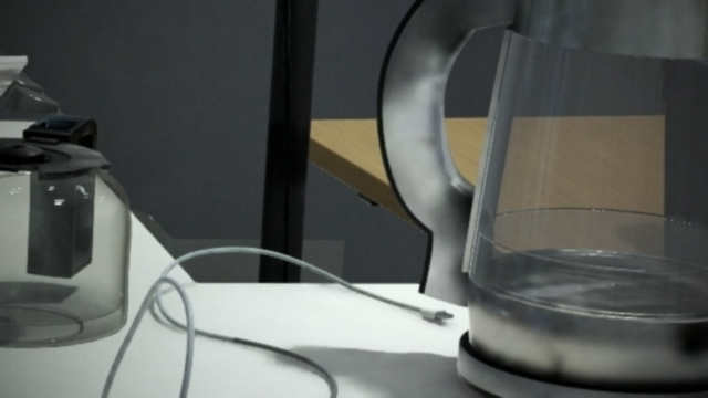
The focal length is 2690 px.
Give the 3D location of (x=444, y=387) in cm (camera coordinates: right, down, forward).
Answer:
(4.7, 9.8, 140.4)

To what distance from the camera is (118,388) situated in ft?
4.465

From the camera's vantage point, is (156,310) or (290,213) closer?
(156,310)

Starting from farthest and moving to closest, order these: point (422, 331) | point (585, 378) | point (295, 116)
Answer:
point (295, 116), point (422, 331), point (585, 378)

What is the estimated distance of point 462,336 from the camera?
1.438 metres

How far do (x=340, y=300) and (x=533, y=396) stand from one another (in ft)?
0.770

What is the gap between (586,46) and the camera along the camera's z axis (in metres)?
1.339

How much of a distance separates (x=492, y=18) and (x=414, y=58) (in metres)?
0.048

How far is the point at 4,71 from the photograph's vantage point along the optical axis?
5.932 ft

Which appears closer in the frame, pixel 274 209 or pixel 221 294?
pixel 221 294

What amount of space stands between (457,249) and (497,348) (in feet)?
0.236

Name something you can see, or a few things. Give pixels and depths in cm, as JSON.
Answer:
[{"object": "charging cable", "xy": [436, 312], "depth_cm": 153.7}]

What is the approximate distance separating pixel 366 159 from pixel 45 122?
1.330 m

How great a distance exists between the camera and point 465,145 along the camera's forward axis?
9.648 feet

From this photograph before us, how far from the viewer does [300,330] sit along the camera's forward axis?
1.500m

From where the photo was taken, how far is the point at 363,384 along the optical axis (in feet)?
4.593

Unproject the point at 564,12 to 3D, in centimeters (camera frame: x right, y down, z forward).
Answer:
(10.5, -9.3, 134.5)

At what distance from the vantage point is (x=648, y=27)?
4.363 feet
